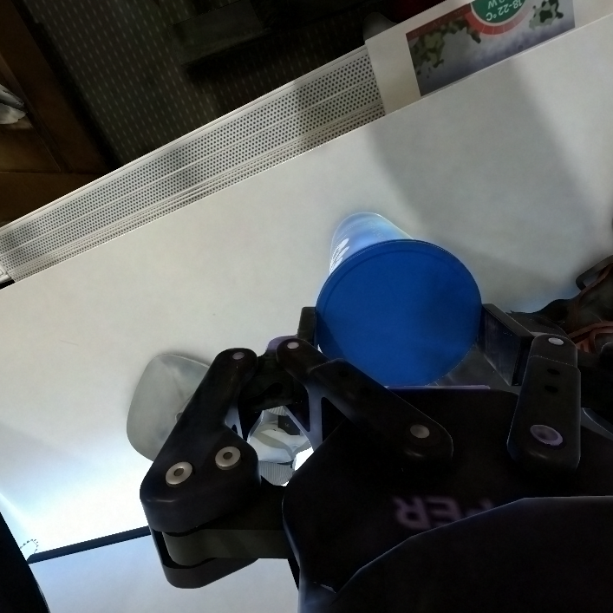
Question: How far is the spot at pixel (261, 394) from where the picture was taken?
Answer: 111 mm

Question: Which is farther away in this picture, the spot at pixel (493, 316) or the spot at pixel (273, 56)?
Answer: the spot at pixel (273, 56)

Question: The spot at pixel (557, 383) — depth?
Answer: 79 mm

Question: The spot at pixel (261, 394) and the spot at pixel (529, 444): distance?
Answer: 77 mm

Question: Range to the spot at pixel (173, 91)?
Answer: 1014 mm

Question: need distance the spot at pixel (273, 56) to the spot at pixel (493, 316)
Answer: 1127 mm

Question: farther from camera: the spot at pixel (529, 444) than the spot at pixel (82, 141)? Return a boolean.
Answer: false

Question: How far is the spot at pixel (82, 141) located from the spot at pixel (173, 91)?
Answer: 313 mm

